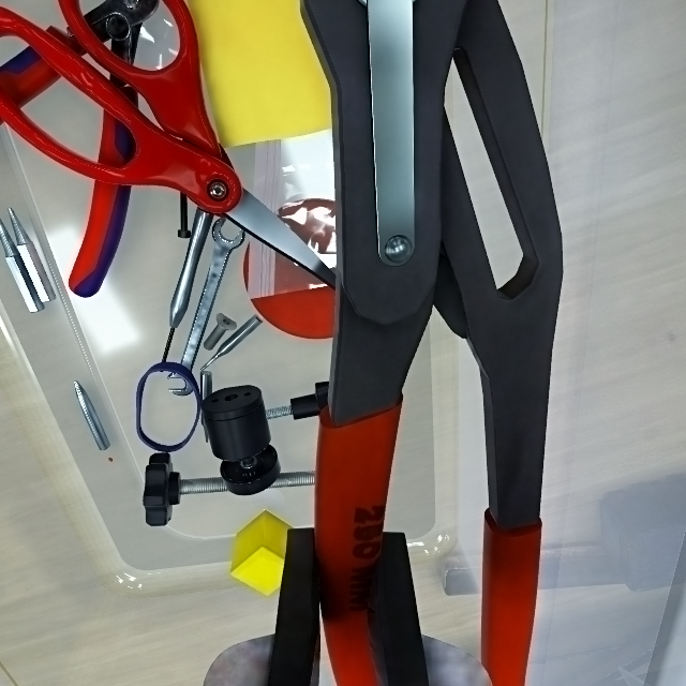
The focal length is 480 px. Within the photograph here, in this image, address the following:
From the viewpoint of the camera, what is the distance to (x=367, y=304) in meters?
0.08

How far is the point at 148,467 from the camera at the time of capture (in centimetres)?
23.2

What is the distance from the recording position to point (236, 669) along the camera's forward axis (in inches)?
3.40

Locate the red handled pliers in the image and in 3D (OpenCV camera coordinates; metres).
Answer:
[376,57], at (0.004, -0.036, 0.060)

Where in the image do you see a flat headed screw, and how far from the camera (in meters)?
(226, 325), 0.218 meters

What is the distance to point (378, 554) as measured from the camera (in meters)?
0.10

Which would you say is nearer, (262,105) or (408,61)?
(408,61)

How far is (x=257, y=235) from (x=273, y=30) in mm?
71

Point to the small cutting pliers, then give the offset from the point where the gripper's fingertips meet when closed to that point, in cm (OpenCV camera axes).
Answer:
(86, 285), offset (-10.8, -7.6, 8.4)

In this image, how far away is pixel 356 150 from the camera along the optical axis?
0.216 ft

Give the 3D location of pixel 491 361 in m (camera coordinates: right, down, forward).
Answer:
(0.027, 0.003, 0.088)

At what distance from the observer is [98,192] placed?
0.19m

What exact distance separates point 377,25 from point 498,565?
109 millimetres

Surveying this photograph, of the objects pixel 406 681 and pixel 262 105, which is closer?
pixel 406 681

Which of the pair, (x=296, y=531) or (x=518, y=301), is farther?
(x=296, y=531)

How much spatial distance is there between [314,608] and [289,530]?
0.02 meters

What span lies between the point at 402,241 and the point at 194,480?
212 mm

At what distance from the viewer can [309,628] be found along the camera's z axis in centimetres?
8.9

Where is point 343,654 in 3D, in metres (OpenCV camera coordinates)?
(0.000, 0.075, 0.117)

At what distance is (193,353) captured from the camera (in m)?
0.23
